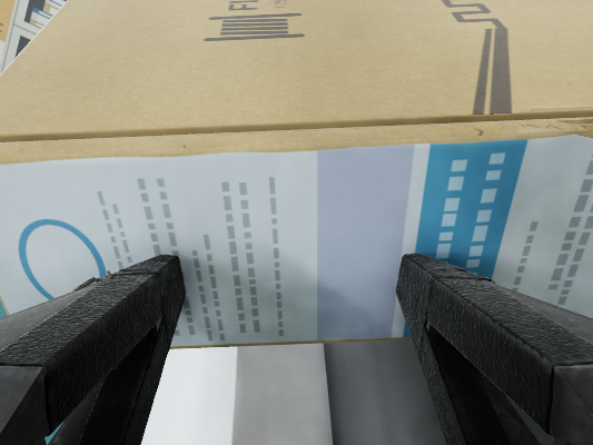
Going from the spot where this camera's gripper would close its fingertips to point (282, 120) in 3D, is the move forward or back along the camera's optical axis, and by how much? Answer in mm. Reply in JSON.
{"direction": "back", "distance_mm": 18}

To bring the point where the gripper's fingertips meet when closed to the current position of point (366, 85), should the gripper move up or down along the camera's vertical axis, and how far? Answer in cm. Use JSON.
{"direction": "up", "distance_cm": 4.6}

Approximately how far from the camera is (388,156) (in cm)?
12.6

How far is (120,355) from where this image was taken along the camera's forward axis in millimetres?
103

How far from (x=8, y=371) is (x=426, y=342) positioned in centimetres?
8.8

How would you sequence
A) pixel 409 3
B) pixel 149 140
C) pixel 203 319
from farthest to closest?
1. pixel 409 3
2. pixel 203 319
3. pixel 149 140

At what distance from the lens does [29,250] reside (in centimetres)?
13.8

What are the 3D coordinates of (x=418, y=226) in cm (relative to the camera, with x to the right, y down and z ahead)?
(3.0, 0.1, 13.9)

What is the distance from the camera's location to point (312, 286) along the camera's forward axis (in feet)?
0.491

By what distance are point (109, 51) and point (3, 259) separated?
0.220ft

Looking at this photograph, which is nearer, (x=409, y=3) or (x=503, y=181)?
(x=503, y=181)

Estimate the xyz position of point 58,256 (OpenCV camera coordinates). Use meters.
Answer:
(-0.060, 0.009, 0.140)

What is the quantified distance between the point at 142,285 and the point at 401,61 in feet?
0.297

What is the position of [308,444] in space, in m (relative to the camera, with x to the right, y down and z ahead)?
(0.007, 0.127, 0.321)

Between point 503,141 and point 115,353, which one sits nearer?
point 115,353

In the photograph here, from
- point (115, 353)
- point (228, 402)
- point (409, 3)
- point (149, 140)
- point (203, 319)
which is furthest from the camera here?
point (228, 402)

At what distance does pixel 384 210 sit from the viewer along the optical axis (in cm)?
13.5

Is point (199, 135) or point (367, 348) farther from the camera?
point (367, 348)

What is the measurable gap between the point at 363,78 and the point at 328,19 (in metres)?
0.046

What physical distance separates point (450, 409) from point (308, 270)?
0.160ft

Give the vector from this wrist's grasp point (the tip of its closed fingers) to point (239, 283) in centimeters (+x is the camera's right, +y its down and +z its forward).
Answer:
(-1.4, 0.4, 0.3)

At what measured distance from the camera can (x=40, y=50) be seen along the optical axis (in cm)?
16.6

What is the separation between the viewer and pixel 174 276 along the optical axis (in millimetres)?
137

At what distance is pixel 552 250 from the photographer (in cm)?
14.7

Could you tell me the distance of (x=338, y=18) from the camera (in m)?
0.181

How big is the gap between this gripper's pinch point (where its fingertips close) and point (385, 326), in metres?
0.036

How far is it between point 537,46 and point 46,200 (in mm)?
136
